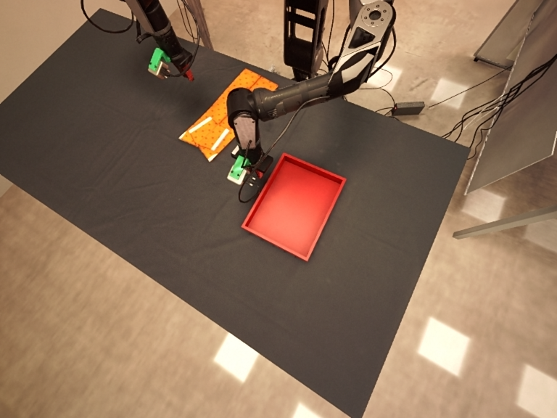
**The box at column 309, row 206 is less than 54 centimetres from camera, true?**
no

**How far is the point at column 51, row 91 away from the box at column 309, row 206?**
123.4 centimetres

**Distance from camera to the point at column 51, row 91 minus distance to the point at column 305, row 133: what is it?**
15.9 centimetres

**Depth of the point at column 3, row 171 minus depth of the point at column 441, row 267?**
-59.9 centimetres

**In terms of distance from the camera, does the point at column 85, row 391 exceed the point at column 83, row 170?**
yes

